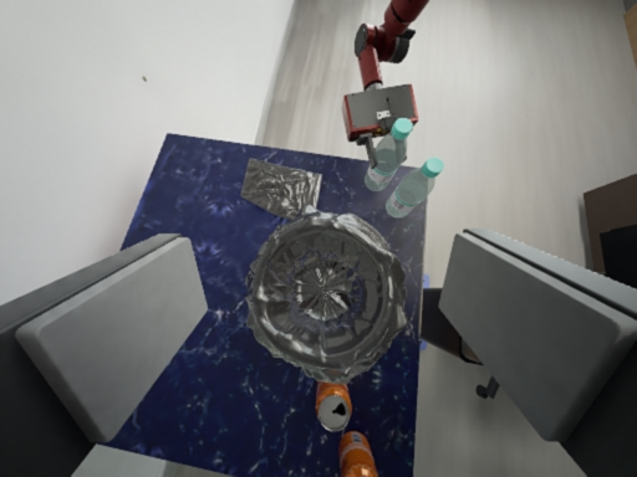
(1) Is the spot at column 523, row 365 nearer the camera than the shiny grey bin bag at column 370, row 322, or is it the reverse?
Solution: The spot at column 523, row 365.
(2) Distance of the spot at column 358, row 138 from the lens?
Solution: 45.8 cm.
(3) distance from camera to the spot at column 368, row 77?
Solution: 45.5 cm.
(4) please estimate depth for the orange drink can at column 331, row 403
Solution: 37.6 cm.
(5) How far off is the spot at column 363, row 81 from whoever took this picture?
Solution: 46.6 cm.
